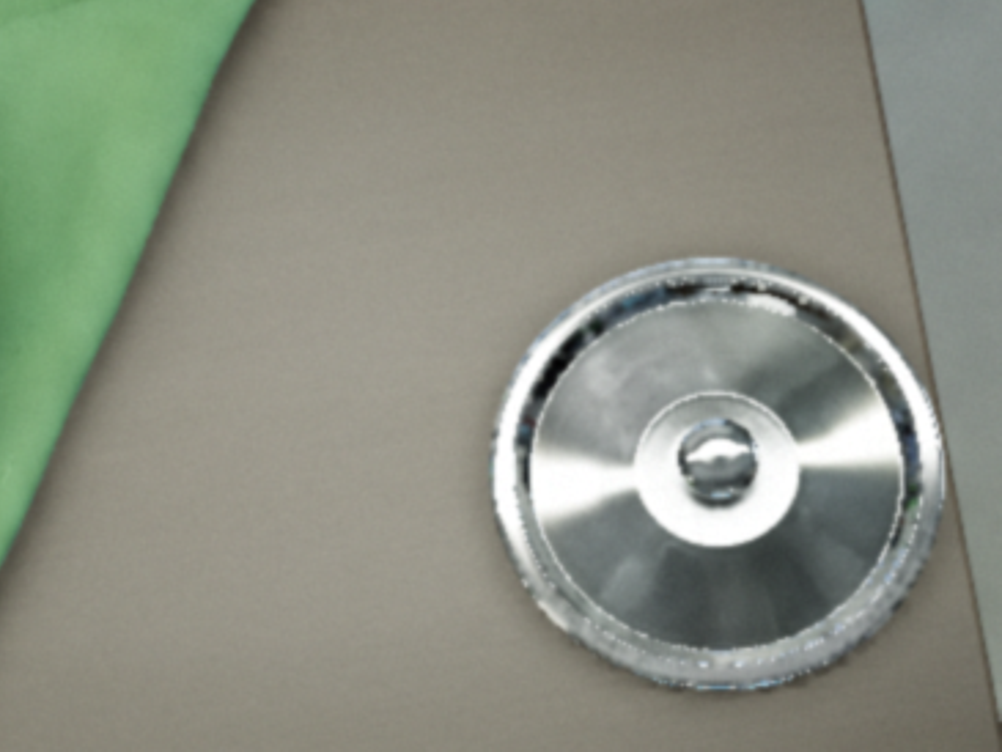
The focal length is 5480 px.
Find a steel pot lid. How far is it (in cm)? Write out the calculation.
Pixel: (726, 550)
Edges: (489, 474), (944, 474)
Span in pixels = 944 - 489 = 455 px
True span ~ 9.9 cm
Depth = focal length * true span / span in pixels = 5480 * 9.9 / 455 = 119.2 cm
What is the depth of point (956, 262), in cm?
196.4
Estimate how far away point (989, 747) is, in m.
1.171
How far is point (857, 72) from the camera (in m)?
1.225
